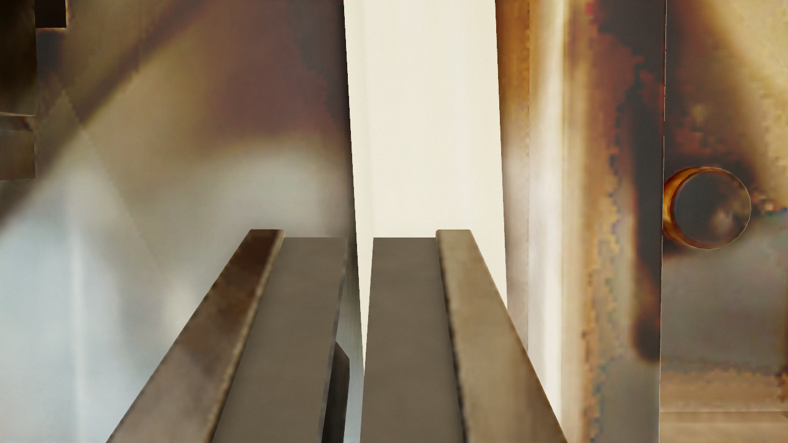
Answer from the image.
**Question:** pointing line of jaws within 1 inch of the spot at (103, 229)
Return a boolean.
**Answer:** False

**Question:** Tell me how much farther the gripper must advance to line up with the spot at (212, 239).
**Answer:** 1.7 inches

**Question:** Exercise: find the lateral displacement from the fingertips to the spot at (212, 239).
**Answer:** Left: 1.1 inches

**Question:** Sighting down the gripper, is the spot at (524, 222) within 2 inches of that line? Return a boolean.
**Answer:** True

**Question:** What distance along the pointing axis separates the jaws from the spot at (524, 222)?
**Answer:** 1.7 inches

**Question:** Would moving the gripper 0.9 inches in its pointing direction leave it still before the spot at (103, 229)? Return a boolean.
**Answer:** True

